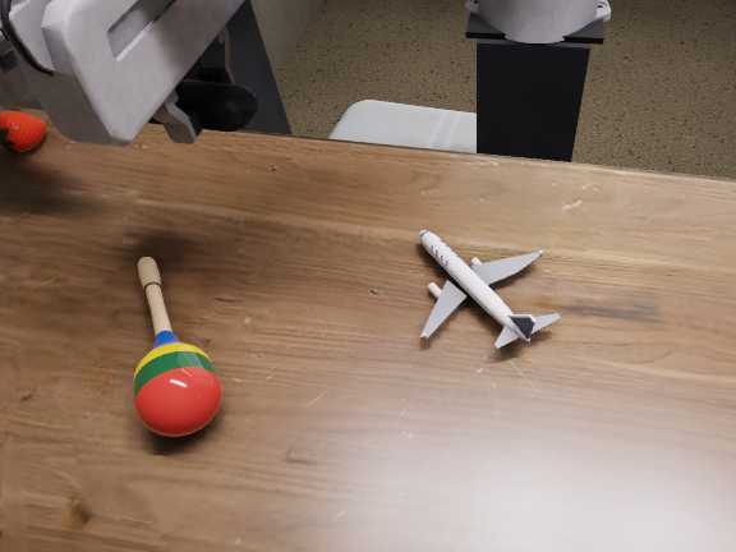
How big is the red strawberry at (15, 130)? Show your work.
Real span ≈ 4.4 cm
Edges: (1, 145), (31, 115)
Span in pixels = √((31 - 1)² + (145 - 115)²) = 42 px
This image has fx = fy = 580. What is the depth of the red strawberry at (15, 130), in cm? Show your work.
Depth = focal length × real span / span in pixels = 580 × 4.4 / 42 = 60.8 cm
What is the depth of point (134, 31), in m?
0.320
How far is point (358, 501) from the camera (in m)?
0.395
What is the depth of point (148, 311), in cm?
49.7
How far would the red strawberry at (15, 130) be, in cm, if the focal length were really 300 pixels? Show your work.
Depth = focal length × real span / span in pixels = 300 × 4.4 / 42 = 31.4 cm
